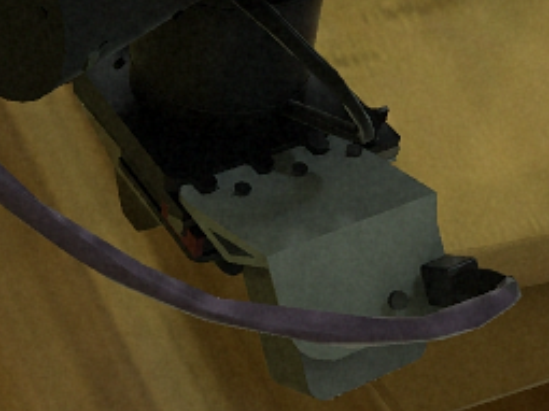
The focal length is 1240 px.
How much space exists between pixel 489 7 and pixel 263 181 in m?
0.245

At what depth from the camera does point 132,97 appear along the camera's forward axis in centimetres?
38.6

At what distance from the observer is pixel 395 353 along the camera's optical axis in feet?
1.152

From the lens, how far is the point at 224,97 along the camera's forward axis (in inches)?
14.39

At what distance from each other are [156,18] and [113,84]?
94 mm

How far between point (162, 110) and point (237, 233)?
0.187 feet

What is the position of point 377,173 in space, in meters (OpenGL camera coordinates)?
(0.030, 0.009, -0.366)

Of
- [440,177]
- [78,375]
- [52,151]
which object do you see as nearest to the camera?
[440,177]

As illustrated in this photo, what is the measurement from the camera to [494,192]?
0.524 m

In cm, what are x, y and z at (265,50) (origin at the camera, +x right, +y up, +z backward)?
(-0.2, 4.4, -35.7)

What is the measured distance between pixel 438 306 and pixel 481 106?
8.38 inches

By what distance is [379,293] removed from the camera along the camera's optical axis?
34.4 cm

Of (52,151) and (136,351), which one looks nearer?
(136,351)

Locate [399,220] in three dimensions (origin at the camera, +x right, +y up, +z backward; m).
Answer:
(0.035, -0.004, -0.346)

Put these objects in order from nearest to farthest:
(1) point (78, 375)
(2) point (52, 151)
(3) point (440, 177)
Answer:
(3) point (440, 177) < (1) point (78, 375) < (2) point (52, 151)

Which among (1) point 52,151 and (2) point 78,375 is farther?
(1) point 52,151

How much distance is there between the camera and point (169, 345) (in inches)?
22.61

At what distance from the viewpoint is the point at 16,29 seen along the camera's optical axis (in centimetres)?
27.8

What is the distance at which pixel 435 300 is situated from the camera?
0.348m

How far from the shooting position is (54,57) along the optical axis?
275 millimetres

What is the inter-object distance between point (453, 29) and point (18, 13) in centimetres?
31.9

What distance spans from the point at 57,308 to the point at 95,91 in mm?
201
